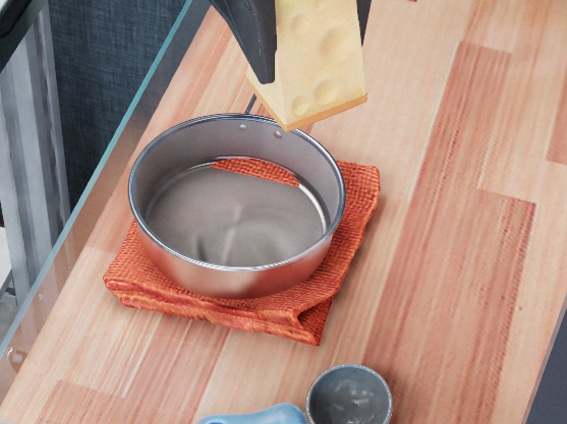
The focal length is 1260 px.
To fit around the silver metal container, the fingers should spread 9.9 cm.
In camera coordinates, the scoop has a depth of 53.5 cm.
